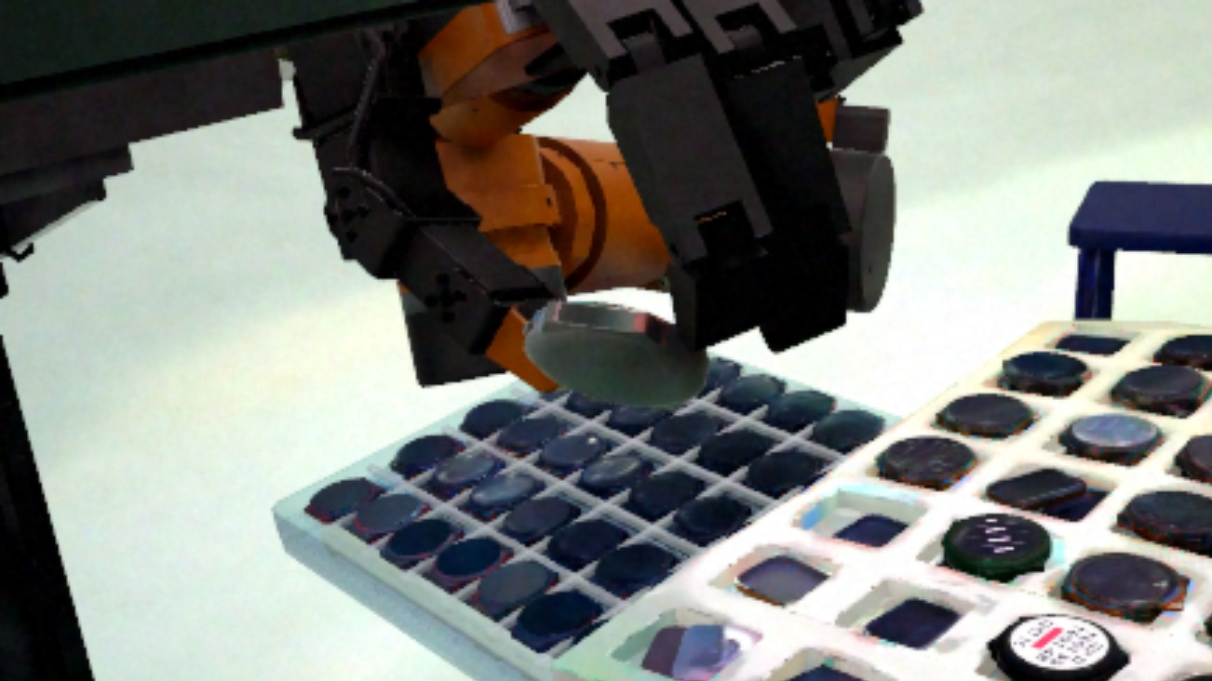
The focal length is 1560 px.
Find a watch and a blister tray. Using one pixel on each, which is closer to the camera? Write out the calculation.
Watch: at (629, 341), depth: about 43.4 cm
Blister tray: at (501, 654), depth: about 101.6 cm
Comparison: 43.4 < 101.6
Closer: watch
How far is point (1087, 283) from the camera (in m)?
2.118
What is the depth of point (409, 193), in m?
0.511
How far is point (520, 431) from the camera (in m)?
1.271
